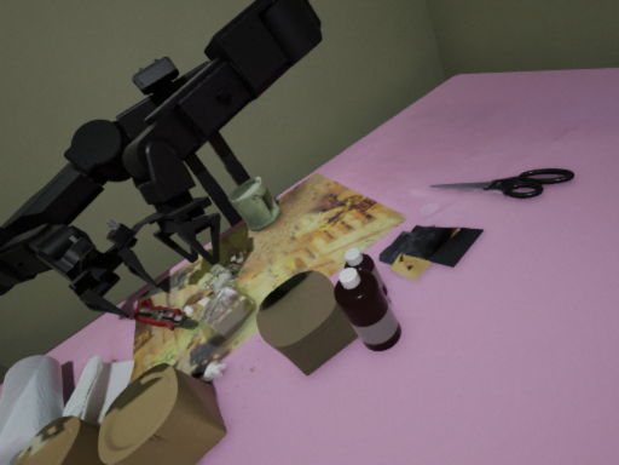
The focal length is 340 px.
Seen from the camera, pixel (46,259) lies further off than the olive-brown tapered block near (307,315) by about 8.8 inches.
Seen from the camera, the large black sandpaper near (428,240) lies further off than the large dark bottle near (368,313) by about 4.8 inches.
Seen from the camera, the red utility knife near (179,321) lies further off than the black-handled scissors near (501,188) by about 4.2 inches.
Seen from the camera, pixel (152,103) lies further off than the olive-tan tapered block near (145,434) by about 18.7 inches.
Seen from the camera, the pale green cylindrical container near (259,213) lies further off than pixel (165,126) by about 7.1 inches.
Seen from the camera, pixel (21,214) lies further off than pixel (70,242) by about 5.9 inches.
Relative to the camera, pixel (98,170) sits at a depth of 31.5 inches.
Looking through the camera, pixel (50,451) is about 13.6 inches away.
